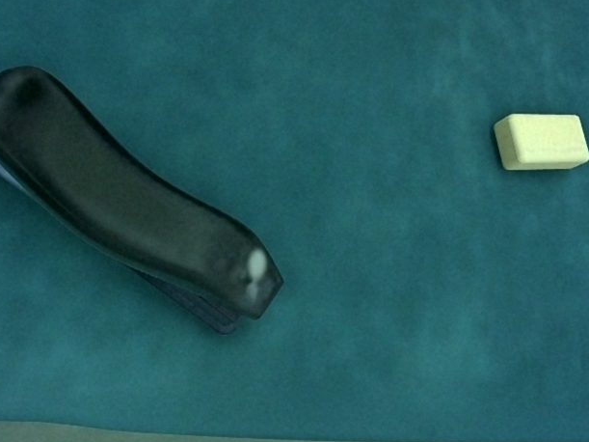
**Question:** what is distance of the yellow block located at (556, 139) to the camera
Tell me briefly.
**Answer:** Looks like 11.5 inches.

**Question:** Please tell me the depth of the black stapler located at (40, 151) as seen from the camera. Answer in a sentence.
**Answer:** The depth is 7.1 inches.

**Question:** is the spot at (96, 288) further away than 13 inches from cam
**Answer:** No.

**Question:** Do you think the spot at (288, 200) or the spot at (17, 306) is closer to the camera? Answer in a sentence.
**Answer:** It's the spot at (17, 306).

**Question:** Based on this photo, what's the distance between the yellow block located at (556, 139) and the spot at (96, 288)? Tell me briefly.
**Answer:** Just about 8.6 inches.

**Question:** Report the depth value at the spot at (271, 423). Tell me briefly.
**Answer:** Roughly 9.2 inches from the viewpoint.

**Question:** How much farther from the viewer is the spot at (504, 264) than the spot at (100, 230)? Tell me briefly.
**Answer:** Approximately 3.9 inches.

